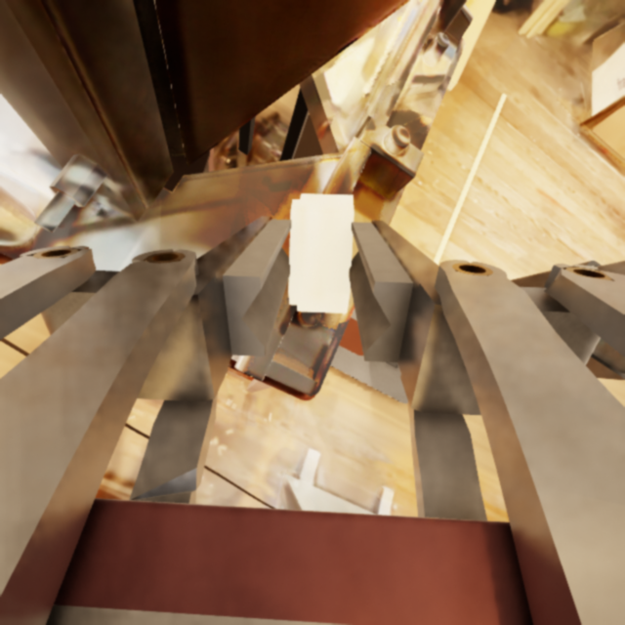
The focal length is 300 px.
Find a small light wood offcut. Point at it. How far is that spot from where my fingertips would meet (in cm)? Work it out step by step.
Where the fingertips would meet: pixel (320, 246), depth ≈ 11.7 cm
Small light wood offcut: pixel (327, 273), depth ≈ 11.6 cm
Forward = object depth − fingertip depth = 11.6 − 11.7 = -0.1 cm
Right of the fingertips ≈ 0.3 cm
Down from the fingertips ≈ 1.1 cm
Total distance = √(forward² + right² + down²) = √((-0.1)² + 0.3² + 1.1²) = 1.1 cm
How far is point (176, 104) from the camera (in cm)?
13.2
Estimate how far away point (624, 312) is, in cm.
3.5
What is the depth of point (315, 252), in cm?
11.5
